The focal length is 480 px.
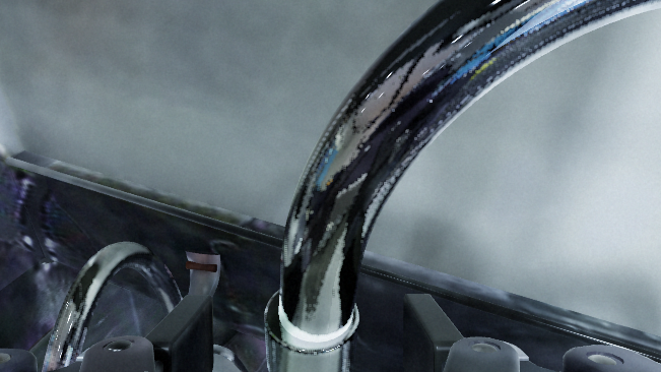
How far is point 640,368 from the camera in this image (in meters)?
0.078

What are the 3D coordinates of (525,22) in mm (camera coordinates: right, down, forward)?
(30, -25, 73)

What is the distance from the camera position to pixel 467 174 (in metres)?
0.245

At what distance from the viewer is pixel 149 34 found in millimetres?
276

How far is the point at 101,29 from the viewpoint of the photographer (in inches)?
11.36

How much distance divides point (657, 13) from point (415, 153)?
15.6 centimetres

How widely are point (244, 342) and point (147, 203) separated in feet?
0.411

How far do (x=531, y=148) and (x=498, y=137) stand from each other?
0.62 inches

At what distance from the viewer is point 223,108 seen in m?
0.283

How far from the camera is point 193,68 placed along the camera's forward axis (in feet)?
0.908

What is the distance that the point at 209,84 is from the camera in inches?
10.96

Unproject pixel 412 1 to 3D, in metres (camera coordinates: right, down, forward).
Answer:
(0.036, -0.081, 0.212)

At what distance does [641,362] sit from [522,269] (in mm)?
190

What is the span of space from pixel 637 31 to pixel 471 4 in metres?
0.151

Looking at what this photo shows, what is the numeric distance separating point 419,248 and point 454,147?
0.070m

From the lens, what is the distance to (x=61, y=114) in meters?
0.343

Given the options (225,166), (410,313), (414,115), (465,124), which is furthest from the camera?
(225,166)

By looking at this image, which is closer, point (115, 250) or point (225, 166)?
point (115, 250)

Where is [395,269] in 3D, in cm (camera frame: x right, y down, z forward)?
(3.8, 4.9, 28.2)

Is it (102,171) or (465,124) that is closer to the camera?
(465,124)

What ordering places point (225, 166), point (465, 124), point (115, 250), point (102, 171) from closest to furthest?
1. point (115, 250)
2. point (465, 124)
3. point (225, 166)
4. point (102, 171)

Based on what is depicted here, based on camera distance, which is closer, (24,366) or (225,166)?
(24,366)

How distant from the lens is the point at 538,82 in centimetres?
20.9
